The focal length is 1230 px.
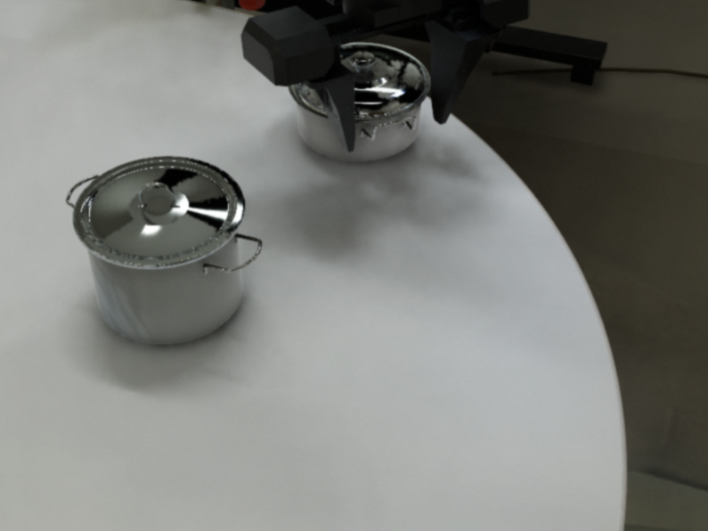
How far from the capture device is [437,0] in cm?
77.5

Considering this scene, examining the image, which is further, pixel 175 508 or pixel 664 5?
pixel 664 5

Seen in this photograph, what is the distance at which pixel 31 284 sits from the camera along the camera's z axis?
764 millimetres

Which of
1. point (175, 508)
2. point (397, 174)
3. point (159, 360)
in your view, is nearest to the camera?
point (175, 508)

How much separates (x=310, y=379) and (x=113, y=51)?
1.277ft

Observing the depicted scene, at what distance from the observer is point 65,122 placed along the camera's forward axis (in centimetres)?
89.4

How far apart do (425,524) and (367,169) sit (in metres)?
0.299

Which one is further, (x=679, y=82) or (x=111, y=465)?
(x=679, y=82)

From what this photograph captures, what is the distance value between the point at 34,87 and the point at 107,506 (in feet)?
1.339

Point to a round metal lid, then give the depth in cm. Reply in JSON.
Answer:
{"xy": [148, 230], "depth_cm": 69.5}

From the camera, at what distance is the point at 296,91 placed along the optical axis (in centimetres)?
85.9

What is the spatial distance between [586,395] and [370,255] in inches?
6.69

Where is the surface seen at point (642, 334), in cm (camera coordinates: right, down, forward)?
(40.8, 9.8, 174.8)

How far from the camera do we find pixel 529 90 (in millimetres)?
2202

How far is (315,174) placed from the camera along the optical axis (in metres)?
0.847

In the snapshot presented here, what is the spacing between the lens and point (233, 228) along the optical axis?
0.697 metres

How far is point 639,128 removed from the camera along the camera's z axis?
2.115 metres

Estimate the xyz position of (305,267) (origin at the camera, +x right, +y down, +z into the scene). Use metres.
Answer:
(-0.030, 0.001, 0.775)
